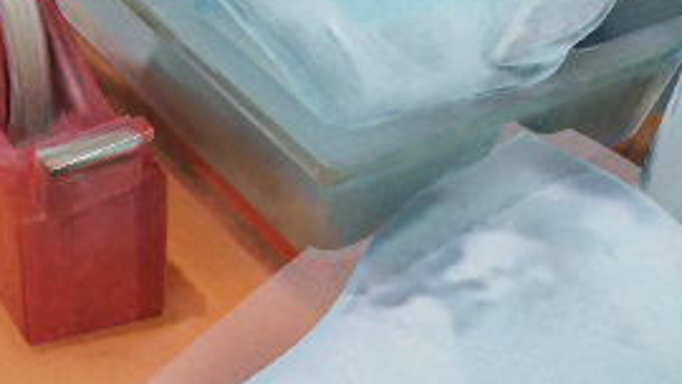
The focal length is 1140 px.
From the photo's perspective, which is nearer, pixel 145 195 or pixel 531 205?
pixel 145 195

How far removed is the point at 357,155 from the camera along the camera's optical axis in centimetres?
37.9

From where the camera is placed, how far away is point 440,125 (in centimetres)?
40.0

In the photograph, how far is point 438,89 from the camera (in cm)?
40.5

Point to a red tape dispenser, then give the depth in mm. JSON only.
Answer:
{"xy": [69, 208], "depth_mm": 386}

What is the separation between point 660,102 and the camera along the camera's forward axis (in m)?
0.584

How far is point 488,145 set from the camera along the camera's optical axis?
0.458 m

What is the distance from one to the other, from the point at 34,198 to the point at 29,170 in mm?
17

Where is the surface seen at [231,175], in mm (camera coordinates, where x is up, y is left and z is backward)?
(7, 45, -469)

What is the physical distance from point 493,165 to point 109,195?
157 millimetres

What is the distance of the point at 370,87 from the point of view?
1.287 feet

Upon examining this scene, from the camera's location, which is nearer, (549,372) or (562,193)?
(549,372)

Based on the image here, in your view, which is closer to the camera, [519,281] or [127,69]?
[519,281]

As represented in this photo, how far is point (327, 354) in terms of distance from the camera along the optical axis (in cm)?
39.3

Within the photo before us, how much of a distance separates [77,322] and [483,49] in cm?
17.5

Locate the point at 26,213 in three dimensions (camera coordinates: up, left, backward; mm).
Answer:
(-7, 107, -386)

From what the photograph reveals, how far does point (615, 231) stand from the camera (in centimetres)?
44.3

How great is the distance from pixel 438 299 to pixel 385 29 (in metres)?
0.098
